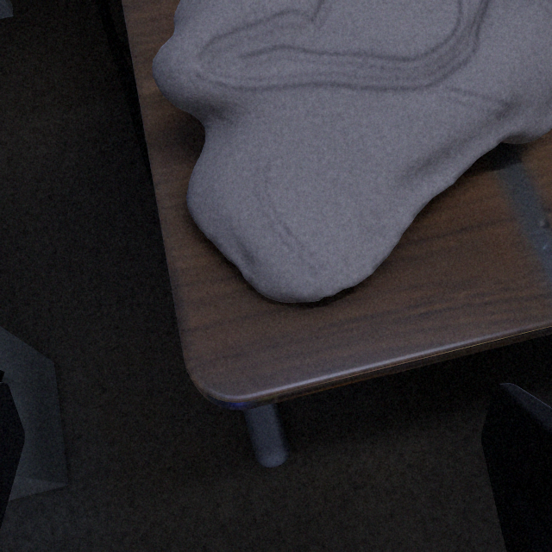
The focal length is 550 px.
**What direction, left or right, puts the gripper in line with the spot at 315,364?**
Right.

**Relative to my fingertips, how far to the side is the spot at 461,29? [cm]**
Best guess: 9.7 centimetres to the right.

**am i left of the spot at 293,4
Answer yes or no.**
yes

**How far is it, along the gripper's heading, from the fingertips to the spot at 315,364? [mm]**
Approximately 155 millimetres.

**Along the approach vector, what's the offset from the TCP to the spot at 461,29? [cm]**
It's 22.9 centimetres.

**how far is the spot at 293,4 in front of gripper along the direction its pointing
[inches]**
9.2 inches ahead.

